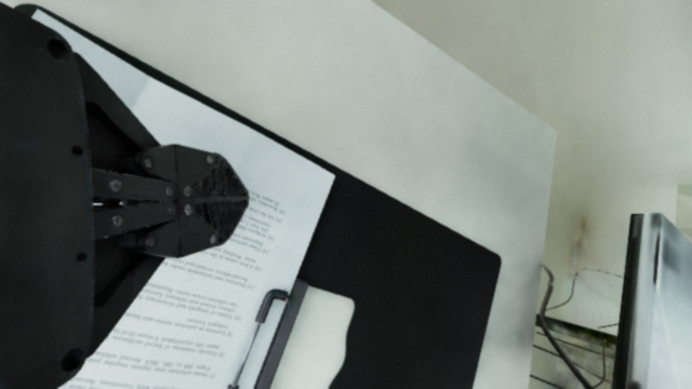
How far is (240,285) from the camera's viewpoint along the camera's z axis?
0.221 meters

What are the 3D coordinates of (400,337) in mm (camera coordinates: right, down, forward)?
(57, 148, 305)

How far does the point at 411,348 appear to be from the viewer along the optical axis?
0.311 meters

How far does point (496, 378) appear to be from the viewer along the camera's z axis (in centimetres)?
38.4

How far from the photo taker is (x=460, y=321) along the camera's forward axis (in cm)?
34.9

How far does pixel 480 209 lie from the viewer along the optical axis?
1.234 ft

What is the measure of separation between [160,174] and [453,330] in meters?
0.345

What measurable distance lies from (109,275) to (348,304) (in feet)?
0.694

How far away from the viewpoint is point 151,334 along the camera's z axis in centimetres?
19.1

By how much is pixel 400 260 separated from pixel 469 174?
0.149 meters

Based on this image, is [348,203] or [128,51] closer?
[128,51]

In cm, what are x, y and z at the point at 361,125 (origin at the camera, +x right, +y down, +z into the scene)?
(1.5, -6.8, 29.0)

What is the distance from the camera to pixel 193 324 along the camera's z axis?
20.3cm

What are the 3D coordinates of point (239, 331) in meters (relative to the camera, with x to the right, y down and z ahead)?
(-0.080, 0.102, 0.220)

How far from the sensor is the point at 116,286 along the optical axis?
97 millimetres

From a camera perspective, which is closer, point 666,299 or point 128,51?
point 128,51

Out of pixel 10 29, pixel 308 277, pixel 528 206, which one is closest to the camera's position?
pixel 10 29

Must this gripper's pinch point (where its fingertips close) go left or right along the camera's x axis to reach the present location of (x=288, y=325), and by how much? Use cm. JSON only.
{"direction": "right", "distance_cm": 2.8}

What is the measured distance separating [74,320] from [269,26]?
24.9 cm

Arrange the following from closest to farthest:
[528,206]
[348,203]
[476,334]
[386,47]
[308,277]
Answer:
[308,277], [348,203], [386,47], [476,334], [528,206]

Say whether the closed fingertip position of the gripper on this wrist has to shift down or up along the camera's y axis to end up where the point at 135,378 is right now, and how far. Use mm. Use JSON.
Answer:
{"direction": "down", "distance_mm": 108}

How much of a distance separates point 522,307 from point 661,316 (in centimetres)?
14.0

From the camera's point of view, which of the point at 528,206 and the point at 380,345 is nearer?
the point at 380,345

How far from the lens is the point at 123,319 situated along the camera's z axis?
0.185 m

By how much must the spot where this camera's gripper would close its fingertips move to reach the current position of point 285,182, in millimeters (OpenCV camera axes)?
(26, -19, 48)

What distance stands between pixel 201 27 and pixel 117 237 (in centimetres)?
18.7

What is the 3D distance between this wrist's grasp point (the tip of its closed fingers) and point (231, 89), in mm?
101
